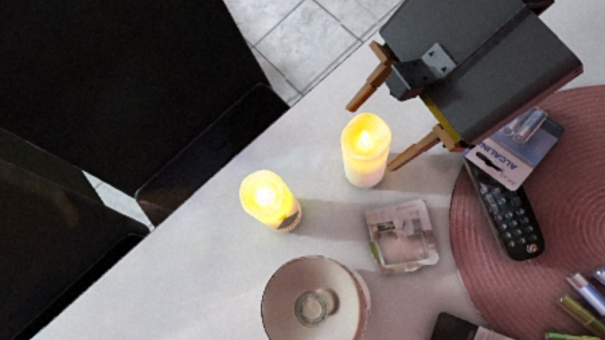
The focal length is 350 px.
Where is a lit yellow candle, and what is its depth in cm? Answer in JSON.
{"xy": [360, 156], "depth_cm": 36.6}
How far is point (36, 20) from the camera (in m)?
0.583
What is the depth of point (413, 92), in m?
0.292
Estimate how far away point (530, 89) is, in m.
0.258
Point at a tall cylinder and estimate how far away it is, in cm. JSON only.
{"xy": [324, 331], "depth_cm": 24.6}
